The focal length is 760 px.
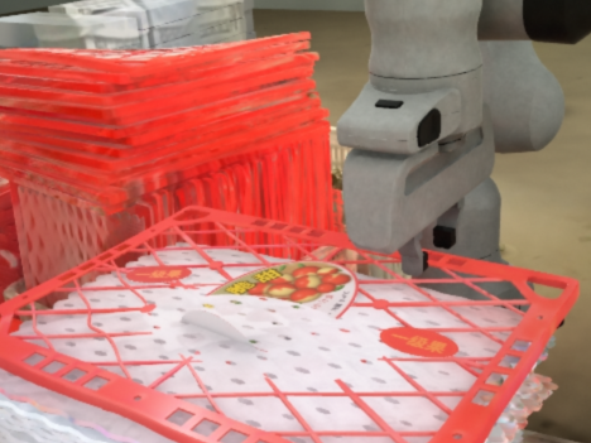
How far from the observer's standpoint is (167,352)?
55.4 centimetres

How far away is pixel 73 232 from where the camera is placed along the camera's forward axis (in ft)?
3.433

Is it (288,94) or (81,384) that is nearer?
(81,384)

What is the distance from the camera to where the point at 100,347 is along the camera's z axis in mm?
574

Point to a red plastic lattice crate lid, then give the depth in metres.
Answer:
(477, 417), 0.452 metres

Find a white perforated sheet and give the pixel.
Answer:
(308,365)

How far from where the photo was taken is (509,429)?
51.3 centimetres

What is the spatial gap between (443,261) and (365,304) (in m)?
0.095

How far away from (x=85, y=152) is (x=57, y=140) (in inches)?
2.01

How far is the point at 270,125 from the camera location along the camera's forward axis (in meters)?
1.106

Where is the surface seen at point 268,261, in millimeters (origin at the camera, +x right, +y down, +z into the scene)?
(-24, 36, 678)

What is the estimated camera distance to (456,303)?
22.82 inches

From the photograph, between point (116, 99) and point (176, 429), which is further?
point (116, 99)

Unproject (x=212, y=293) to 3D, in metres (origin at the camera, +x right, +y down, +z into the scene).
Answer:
(-0.068, 0.059, 0.631)

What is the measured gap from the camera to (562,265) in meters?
1.625

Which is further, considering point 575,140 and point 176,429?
point 575,140

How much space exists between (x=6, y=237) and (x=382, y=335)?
817mm

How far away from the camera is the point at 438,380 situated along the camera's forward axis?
1.623 feet

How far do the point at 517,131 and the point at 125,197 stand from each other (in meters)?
0.468
